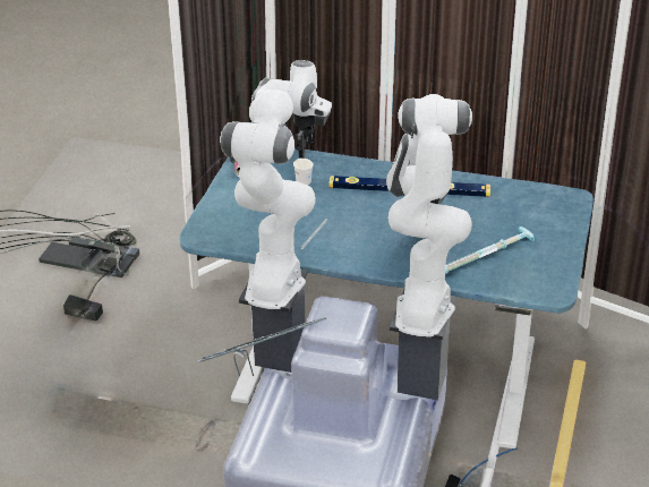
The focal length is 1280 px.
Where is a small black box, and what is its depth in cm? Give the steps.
Position in the image: (92, 309)
Endpoints: (63, 303), (103, 312)
Size in the image = √((103 − 63)² + (312 − 303)²) = 41 px
Physical size ≈ 16.3 cm
Distance = focal length × physical size ÷ size in the image = 1280 × 16.3 ÷ 41 = 508.9 cm
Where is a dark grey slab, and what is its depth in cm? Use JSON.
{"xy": [68, 253], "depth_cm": 548.1}
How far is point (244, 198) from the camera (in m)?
3.977
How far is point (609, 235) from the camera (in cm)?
486.2
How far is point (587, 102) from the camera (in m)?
4.685
